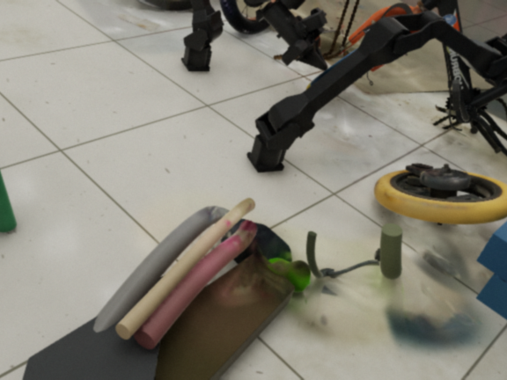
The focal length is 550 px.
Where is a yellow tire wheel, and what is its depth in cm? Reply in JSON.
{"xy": [474, 209], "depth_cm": 99.6}
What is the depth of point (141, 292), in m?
0.755
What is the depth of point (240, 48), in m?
1.688
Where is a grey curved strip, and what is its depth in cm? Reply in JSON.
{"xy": [149, 277], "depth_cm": 76.9}
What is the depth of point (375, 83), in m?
1.667
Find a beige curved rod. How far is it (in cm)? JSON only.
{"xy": [126, 330], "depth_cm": 65.9}
